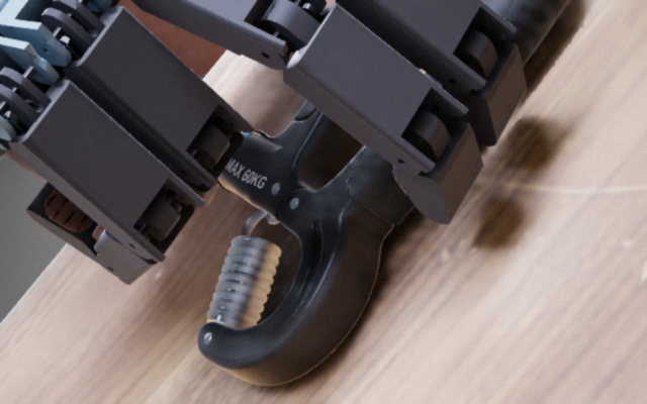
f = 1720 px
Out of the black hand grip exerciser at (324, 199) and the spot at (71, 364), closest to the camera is the black hand grip exerciser at (324, 199).
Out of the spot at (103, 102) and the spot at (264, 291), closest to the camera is the spot at (103, 102).
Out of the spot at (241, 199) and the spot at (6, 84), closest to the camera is the spot at (6, 84).
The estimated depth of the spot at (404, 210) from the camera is 20.0 inches.
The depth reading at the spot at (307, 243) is 20.1 inches.
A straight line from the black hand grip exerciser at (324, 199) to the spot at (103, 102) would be 3.2 inches long.
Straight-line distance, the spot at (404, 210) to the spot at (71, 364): 6.3 inches.
